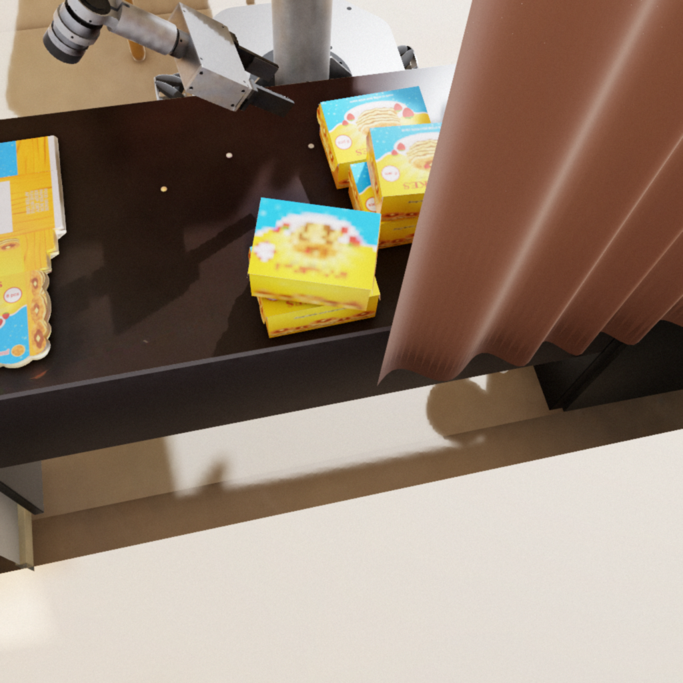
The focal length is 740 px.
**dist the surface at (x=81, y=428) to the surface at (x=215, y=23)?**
681 millimeters

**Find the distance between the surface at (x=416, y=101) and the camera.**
1183 millimeters

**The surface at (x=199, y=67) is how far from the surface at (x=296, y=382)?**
537 millimeters

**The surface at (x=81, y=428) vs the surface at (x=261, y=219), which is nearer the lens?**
The surface at (x=261, y=219)

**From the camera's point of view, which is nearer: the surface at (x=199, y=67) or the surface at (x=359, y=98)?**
The surface at (x=199, y=67)

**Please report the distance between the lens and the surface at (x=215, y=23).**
1071 millimeters

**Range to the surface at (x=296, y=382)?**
1272 millimeters

